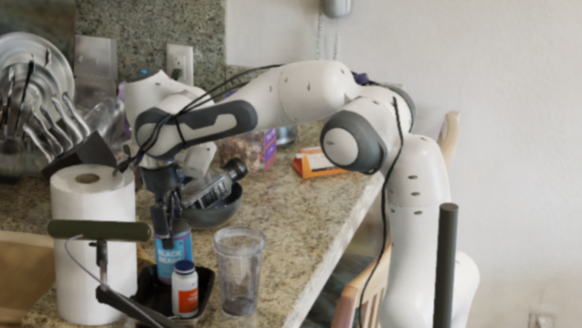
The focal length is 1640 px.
**Question:** Which one's further back, the clear plastic cup located at (241, 268) or the spot at (206, 2)?
(1) the clear plastic cup located at (241, 268)
(2) the spot at (206, 2)
**Answer:** (2)

**Question:** Check whether the distance from the camera to the knife located at (63, 137) exceeds 3 meters.
(1) Yes
(2) No
**Answer:** (1)

**Question:** How far is the clear plastic cup located at (241, 268) to the spot at (488, 154)?
(1) 1.13 meters
(2) 0.73 meters
**Answer:** (1)

**Question:** Camera-to-spot at (548, 306) range?
(1) 4.20 meters
(2) 2.14 meters
**Answer:** (1)

**Question:** I need the depth offset of the spot at (488, 154) relative to the spot at (83, 173), please.
(1) 0.95 meters
(2) 1.84 meters
(3) 0.49 meters
(4) 3.58 meters
**Answer:** (1)

